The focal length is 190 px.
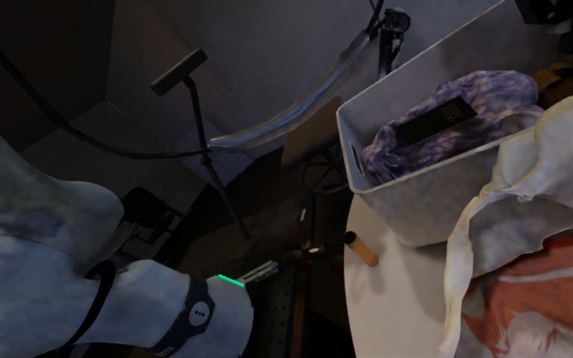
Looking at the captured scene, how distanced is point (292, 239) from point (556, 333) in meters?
0.405

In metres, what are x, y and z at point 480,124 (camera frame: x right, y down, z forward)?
(0.288, -0.081, 0.283)

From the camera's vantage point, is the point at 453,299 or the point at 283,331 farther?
the point at 283,331

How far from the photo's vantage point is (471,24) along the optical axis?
328 millimetres

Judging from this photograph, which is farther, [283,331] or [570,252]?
[283,331]

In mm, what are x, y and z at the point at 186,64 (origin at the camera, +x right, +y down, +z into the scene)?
(-259, -298, 496)

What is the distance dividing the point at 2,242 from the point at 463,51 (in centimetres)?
72.0

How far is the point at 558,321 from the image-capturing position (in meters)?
0.180

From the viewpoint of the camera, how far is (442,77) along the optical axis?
0.381 meters

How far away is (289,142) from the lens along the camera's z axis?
1139mm

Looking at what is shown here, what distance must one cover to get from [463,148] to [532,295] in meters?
0.201

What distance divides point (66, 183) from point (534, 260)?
0.574 m

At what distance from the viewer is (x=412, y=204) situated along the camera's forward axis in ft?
0.774

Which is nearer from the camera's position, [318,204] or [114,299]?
[114,299]

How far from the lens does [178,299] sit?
0.998 ft

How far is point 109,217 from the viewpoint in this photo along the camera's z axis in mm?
300

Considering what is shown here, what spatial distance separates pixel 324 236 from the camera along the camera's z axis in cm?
140.4
